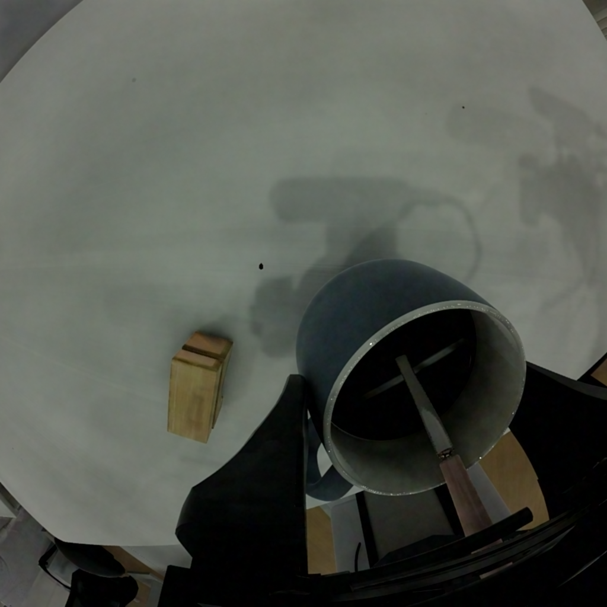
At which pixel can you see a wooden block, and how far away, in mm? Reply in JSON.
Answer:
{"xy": [192, 409], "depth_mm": 173}

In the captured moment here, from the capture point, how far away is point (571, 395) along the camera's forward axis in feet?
0.223

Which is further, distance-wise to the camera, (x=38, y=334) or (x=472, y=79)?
(x=38, y=334)

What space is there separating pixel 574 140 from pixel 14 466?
0.837 metres

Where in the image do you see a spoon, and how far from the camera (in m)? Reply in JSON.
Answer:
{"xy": [458, 491], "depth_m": 0.084}

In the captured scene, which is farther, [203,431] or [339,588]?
[203,431]

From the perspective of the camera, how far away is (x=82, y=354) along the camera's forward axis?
0.211 meters

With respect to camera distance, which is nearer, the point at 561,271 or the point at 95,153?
the point at 95,153

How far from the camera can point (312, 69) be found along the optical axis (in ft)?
0.522

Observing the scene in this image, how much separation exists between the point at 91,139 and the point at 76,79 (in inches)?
2.72

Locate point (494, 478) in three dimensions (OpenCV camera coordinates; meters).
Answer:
(1.121, 1.027, 1.286)

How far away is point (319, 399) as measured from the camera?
9.1 cm

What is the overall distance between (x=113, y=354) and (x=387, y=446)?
8.54 inches

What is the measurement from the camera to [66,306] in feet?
0.654

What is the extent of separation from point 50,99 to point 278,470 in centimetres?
31.7

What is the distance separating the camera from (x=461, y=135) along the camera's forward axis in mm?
172

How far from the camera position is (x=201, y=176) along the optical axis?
7.02 inches

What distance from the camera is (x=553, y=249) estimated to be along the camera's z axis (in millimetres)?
195

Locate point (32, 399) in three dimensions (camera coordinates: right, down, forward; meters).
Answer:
(-0.306, 0.108, 0.226)
